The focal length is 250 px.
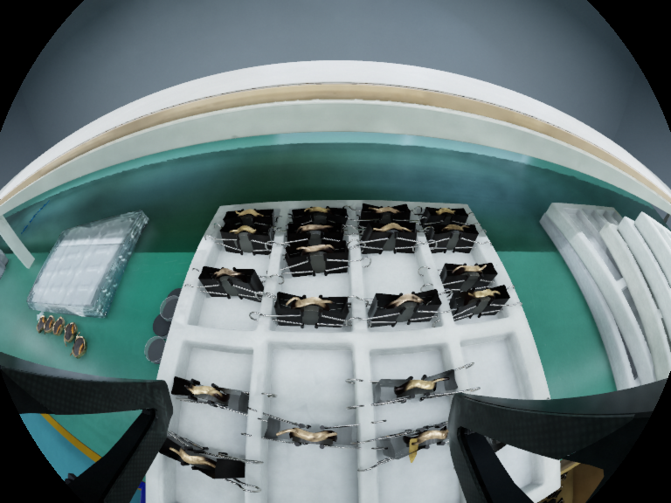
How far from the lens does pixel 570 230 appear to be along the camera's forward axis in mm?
338

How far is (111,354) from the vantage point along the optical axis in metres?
0.242

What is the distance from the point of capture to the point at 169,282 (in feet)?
1.111

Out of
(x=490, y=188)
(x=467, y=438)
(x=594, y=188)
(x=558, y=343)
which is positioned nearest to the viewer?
(x=467, y=438)

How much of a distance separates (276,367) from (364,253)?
7.54 inches

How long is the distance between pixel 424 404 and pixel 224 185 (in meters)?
0.570

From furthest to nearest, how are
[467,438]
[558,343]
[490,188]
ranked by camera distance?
[490,188]
[558,343]
[467,438]

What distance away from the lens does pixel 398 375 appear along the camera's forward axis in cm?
23.6

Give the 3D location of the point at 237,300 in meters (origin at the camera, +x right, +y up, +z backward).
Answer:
(-0.128, -0.064, -0.298)

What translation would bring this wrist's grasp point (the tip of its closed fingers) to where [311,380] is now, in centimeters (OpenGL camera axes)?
(-1.4, -8.5, -17.3)

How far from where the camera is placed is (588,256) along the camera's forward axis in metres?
0.295

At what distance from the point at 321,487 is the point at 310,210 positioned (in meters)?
0.345

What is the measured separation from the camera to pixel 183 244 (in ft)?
1.302

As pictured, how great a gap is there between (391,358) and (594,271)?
0.442 meters

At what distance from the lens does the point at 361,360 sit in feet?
0.741

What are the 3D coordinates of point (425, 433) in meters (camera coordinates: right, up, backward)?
(0.076, -0.154, -0.158)

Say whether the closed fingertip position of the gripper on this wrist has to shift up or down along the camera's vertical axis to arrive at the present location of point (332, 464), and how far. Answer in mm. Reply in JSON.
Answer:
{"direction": "down", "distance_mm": 153}

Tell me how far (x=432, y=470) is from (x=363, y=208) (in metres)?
0.356

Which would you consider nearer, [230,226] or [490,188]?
[230,226]

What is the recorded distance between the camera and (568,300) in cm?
30.1

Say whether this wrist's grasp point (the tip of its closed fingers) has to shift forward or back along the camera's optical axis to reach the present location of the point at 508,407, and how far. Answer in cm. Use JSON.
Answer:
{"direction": "back", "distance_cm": 2.4}

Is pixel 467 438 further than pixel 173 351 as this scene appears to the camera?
No

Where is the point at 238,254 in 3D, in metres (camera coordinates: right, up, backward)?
(-0.147, -0.005, -0.351)

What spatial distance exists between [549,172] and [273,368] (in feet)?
3.507

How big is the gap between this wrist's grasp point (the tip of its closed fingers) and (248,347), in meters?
0.197

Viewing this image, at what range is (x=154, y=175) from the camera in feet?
1.974

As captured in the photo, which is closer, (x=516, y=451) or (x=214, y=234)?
(x=516, y=451)
